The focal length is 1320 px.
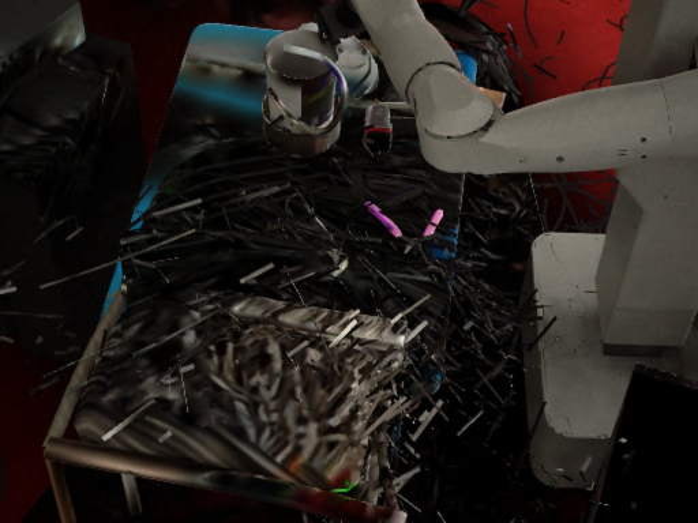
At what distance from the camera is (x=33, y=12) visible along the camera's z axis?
2.506 m

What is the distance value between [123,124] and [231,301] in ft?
2.211

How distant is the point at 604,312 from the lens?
2486 millimetres

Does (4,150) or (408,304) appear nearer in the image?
(408,304)

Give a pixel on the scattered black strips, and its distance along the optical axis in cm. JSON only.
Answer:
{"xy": [507, 307], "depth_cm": 242.9}

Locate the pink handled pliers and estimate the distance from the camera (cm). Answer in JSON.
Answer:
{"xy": [375, 210], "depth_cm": 241.2}

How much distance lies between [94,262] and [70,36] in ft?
1.558

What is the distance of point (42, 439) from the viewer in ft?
8.861

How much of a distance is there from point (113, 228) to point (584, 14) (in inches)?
59.87

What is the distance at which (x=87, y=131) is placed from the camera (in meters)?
2.518

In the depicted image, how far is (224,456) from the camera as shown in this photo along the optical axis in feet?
6.582

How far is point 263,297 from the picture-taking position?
2240mm

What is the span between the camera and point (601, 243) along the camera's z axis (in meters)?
2.743

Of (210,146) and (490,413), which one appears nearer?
(210,146)

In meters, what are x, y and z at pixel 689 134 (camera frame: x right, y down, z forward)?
(0.460, -0.172, 1.787)

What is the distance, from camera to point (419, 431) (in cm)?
205.9

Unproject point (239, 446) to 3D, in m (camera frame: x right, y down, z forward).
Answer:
(-0.166, 0.279, 1.997)

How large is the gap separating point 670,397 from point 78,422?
0.967 metres

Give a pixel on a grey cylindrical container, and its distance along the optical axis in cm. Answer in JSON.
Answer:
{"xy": [299, 55], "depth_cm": 252.1}

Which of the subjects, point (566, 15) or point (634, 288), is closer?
point (634, 288)
